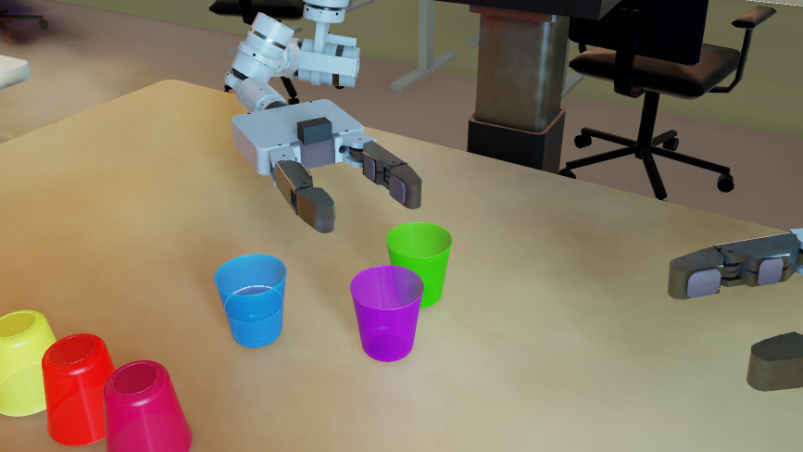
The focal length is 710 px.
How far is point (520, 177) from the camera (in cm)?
114.7
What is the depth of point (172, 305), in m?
0.861
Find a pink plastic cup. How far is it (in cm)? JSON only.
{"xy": [152, 402], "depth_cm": 61.6}
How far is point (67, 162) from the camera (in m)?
1.220
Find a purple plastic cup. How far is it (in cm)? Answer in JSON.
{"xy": [377, 294], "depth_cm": 79.4}
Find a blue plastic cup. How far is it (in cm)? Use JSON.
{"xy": [246, 314], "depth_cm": 75.4}
